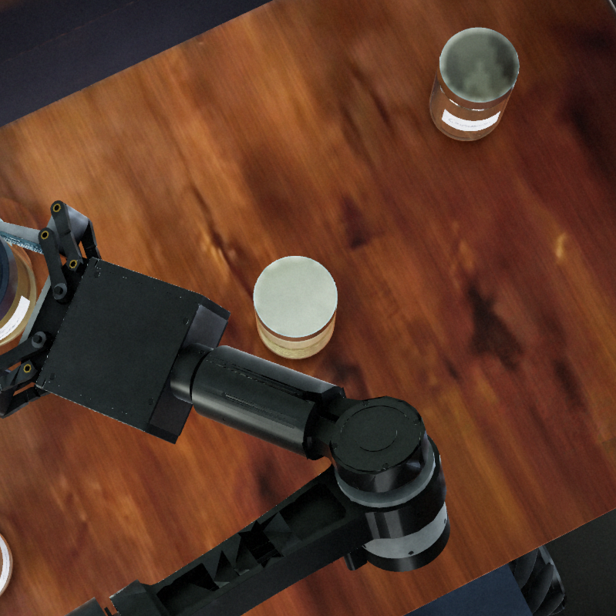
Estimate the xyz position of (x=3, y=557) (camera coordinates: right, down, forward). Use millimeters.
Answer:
(-282, 231, 1320)

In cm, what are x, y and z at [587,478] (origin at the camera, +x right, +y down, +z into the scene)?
(27.1, 16.5, 139.3)

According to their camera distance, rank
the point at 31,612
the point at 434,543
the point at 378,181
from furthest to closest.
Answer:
the point at 378,181
the point at 31,612
the point at 434,543

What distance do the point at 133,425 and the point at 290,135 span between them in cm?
63.6

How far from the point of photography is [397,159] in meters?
1.462

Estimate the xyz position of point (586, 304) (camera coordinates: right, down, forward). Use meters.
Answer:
(0.276, -0.004, 1.431)

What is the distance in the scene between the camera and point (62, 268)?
955 millimetres

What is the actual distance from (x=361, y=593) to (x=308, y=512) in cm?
54.2

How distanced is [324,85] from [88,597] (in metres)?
0.565

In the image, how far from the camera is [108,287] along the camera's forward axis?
928mm

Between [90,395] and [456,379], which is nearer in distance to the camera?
[90,395]

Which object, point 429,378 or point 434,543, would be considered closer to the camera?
point 434,543

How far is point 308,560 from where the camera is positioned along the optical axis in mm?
835

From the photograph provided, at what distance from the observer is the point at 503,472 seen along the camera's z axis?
139.4 cm

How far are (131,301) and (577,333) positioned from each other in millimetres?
633

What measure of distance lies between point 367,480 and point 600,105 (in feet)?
2.534

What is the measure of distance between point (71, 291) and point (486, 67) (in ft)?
1.863

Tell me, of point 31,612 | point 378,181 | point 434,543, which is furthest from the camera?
point 378,181

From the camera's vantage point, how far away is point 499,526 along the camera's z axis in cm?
138.3

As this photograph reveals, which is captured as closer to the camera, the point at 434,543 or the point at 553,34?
the point at 434,543

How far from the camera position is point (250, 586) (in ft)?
2.700

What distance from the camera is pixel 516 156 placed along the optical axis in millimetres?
1464

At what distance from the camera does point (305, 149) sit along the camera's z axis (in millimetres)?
1464
